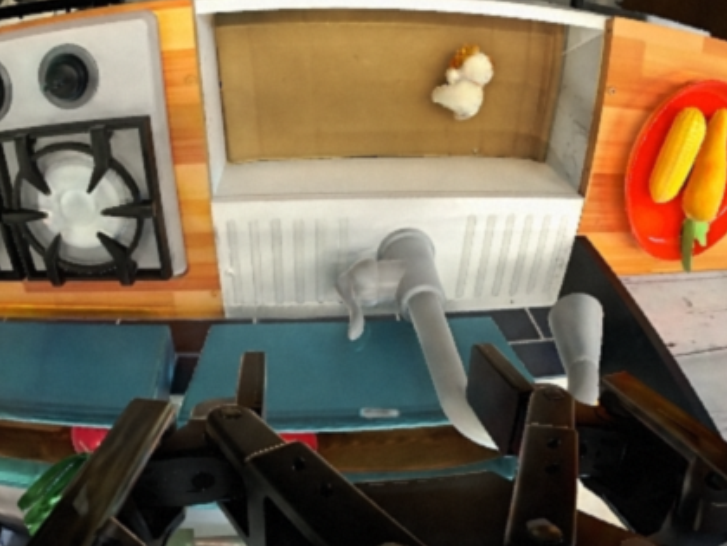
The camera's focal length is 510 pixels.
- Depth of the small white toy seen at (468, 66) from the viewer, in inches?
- 16.0 inches.
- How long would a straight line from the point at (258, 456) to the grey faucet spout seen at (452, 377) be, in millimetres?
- 217 millimetres.
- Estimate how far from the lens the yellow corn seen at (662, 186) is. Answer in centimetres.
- 39.3 centimetres.
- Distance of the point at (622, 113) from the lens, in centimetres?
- 38.3 centimetres.
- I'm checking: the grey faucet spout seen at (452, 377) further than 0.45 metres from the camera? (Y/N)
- N.
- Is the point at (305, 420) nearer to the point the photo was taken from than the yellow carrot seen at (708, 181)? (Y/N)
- Y.
